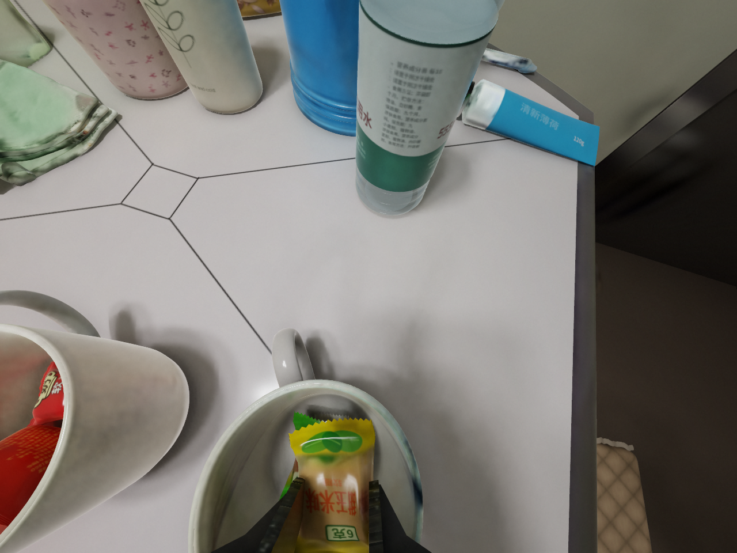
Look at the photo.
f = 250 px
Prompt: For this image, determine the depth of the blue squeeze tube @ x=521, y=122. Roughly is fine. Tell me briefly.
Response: Somewhere near 24 cm.

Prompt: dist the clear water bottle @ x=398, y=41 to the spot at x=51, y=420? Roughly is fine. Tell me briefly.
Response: My estimate is 22 cm.

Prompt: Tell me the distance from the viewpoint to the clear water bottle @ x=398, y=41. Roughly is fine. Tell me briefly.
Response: The camera is 10 cm from the clear water bottle @ x=398, y=41.

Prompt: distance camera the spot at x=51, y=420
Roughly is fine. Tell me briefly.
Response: 11 cm.

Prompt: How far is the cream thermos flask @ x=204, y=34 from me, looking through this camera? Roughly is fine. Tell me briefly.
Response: Close to 18 cm.

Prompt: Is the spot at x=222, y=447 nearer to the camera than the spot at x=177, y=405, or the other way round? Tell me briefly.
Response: Going with the spot at x=222, y=447.

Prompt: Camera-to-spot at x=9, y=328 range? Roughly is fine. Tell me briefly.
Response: I'd estimate 9 cm.

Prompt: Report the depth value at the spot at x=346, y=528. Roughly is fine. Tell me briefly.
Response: 8 cm.

